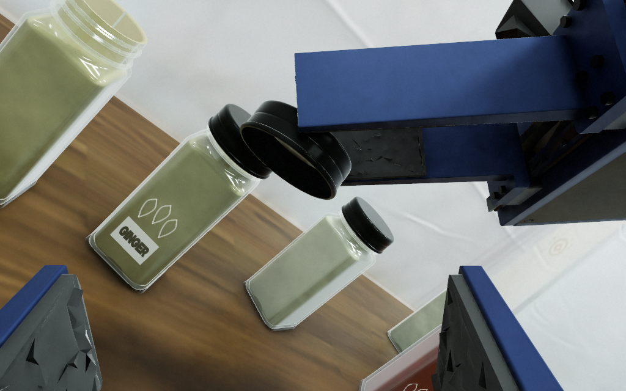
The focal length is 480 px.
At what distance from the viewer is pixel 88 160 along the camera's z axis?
30.1cm

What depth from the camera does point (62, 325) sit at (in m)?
0.075

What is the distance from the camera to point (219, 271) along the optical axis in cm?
33.1

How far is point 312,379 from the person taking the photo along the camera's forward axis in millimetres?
330

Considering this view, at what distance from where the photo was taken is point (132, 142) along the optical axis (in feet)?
1.182

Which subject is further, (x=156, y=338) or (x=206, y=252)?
(x=206, y=252)

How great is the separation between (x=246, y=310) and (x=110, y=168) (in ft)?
0.421

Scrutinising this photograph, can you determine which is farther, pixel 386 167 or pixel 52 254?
pixel 52 254

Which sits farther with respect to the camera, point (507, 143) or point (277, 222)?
point (277, 222)

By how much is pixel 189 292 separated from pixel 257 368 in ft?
0.202

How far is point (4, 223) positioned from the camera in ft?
0.712

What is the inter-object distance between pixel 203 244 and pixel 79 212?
96 mm

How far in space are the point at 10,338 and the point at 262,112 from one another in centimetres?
11.0

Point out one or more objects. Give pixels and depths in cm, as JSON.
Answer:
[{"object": "clear spice jar", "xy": [195, 181], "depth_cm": 23.1}]

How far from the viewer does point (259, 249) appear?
404 millimetres

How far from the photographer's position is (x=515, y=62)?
15.2cm

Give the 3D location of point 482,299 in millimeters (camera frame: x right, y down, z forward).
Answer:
(25, 16, 73)

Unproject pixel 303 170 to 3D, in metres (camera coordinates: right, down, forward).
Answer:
(-0.004, -0.010, 0.192)
